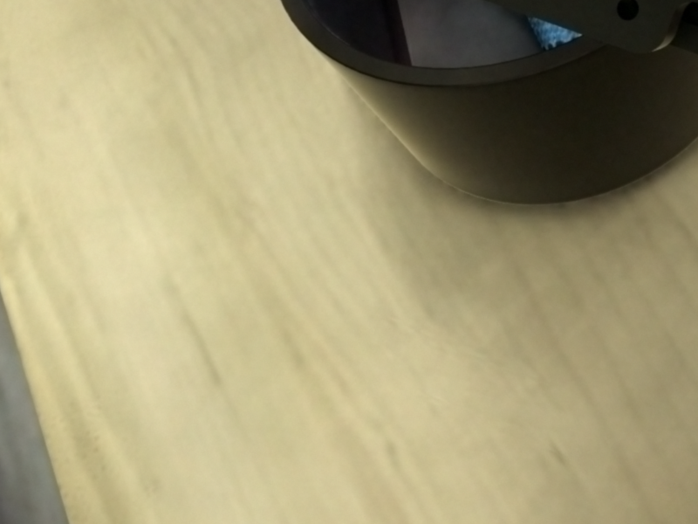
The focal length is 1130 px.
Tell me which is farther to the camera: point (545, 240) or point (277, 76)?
point (277, 76)

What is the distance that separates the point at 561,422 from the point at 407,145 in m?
0.068

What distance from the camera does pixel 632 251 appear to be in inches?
9.35

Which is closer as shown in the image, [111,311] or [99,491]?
[99,491]

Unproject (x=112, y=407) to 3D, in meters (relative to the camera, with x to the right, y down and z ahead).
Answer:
(-0.056, 0.035, 0.271)

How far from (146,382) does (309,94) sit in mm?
84

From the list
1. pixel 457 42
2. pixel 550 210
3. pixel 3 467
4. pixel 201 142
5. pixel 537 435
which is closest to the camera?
pixel 537 435

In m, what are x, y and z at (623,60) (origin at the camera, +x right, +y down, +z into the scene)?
(0.048, -0.035, 0.198)

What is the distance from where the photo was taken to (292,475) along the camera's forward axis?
0.244 meters

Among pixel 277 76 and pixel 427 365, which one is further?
pixel 277 76

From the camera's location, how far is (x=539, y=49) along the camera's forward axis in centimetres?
26.6

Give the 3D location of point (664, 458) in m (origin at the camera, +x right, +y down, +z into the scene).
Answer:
(0.060, 0.037, 0.215)

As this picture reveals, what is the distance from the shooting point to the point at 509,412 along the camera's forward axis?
23.2 centimetres

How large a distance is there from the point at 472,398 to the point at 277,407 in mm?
45

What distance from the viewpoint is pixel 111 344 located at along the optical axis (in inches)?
11.00

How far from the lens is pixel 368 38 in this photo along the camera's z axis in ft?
0.860

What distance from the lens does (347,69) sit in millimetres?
213

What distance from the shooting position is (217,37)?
0.315 meters

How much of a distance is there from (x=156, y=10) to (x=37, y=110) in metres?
0.045

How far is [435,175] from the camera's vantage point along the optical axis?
259mm

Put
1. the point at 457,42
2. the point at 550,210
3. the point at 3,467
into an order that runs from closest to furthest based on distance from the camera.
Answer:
the point at 550,210 → the point at 457,42 → the point at 3,467

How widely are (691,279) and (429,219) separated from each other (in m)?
0.061
